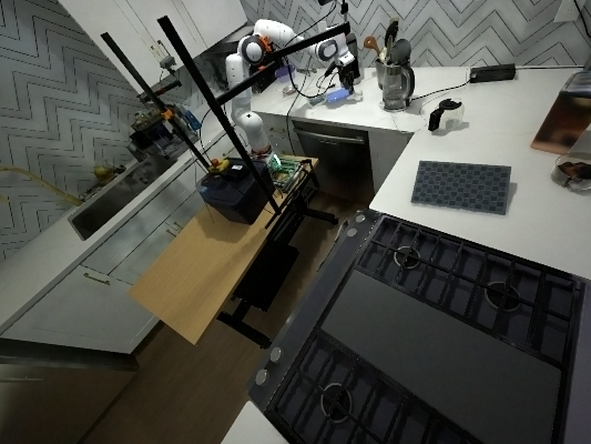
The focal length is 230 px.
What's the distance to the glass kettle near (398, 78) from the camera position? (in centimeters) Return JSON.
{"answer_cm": 109.4}
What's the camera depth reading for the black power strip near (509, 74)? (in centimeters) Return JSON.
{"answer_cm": 104.4}
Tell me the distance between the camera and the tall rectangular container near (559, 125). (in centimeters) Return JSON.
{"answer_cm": 70.5}
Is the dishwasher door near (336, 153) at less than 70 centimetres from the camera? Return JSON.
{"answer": false}
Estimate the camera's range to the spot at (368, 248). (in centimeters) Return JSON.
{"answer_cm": 82.5}
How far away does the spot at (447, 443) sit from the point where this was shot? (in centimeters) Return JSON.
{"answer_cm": 48.7}
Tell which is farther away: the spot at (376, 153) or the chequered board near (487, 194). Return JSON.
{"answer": "spot at (376, 153)"}
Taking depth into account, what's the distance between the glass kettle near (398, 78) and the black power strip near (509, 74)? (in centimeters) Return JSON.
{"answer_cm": 55.9}
